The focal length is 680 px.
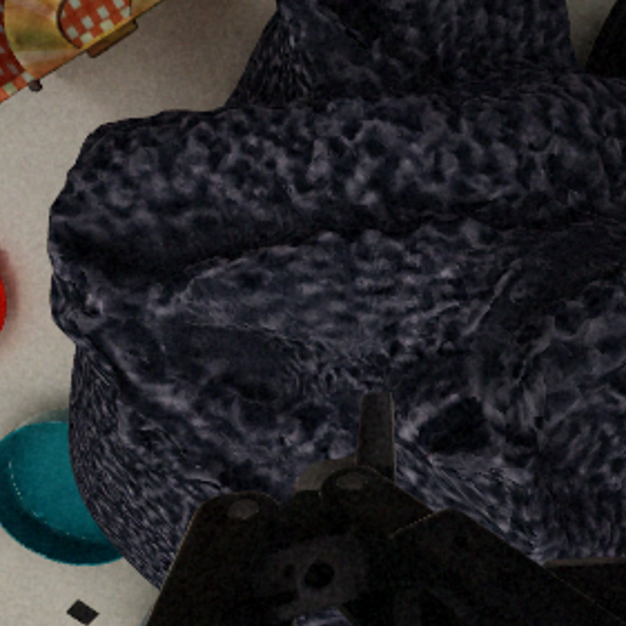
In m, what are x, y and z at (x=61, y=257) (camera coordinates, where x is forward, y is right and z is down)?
(0.266, -0.087, -0.018)

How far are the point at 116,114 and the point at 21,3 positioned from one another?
10.7 centimetres

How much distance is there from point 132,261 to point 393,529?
0.20 m

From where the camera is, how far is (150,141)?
280 millimetres

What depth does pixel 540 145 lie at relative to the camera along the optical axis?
0.834ft

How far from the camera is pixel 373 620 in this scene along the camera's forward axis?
113 millimetres

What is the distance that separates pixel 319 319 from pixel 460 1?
0.17 m

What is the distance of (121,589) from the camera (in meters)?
0.53

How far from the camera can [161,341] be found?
0.28 meters

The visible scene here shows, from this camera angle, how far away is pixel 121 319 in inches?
10.56

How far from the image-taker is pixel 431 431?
239 mm

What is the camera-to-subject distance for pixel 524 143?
25.3 centimetres

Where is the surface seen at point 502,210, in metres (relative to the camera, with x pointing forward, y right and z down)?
(0.254, 0.073, -0.038)

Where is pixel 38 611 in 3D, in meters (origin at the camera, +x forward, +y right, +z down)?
(0.548, -0.208, 0.236)

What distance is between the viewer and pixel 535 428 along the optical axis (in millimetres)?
209
